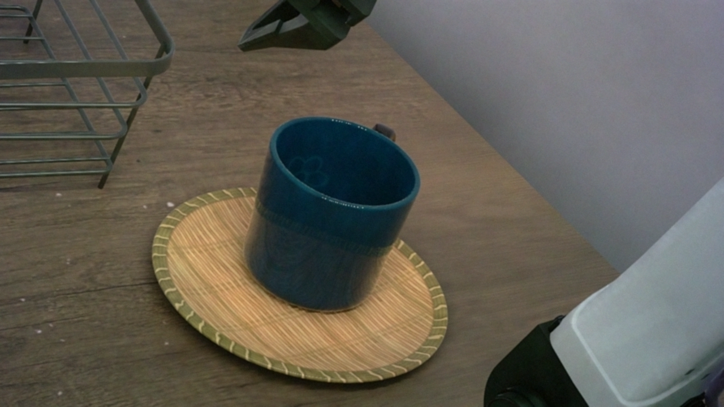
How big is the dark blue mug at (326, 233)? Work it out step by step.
Real span: about 11.8 cm
Endpoints: (308, 309), (355, 122)
Span in pixels = sqrt((355 - 308)^2 + (309 - 122)^2) = 193 px
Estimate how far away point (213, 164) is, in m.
1.017
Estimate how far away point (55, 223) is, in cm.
91.7
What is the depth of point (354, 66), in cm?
118.6
